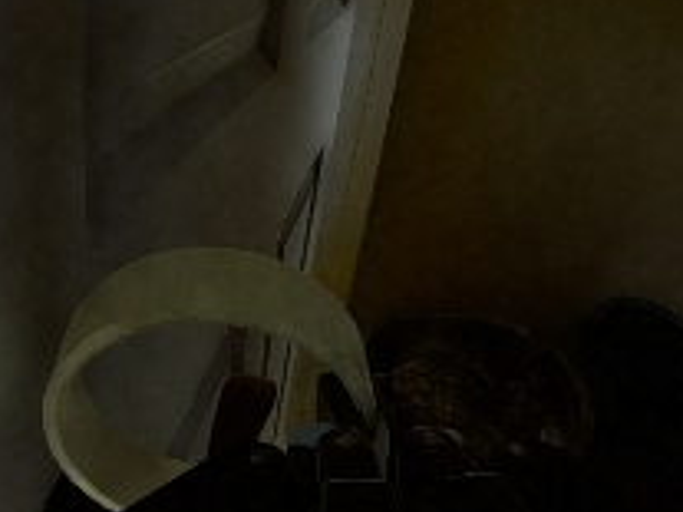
Give me the range from the camera to point <635, 259>. Answer in inches. Number only. Answer: 50.1
Which of point <681, 308> and point <433, 279> is the camera farther from? Answer: point <681, 308>
Which is further off, point <417, 216> or point <384, 94>? Answer: point <417, 216>
Do you think point <410, 61> or point <153, 467> is closer to the camera? Answer: point <153, 467>
In the actual world, point <433, 279> is how far from point <153, 467>, in inches? Number only. Answer: 41.5
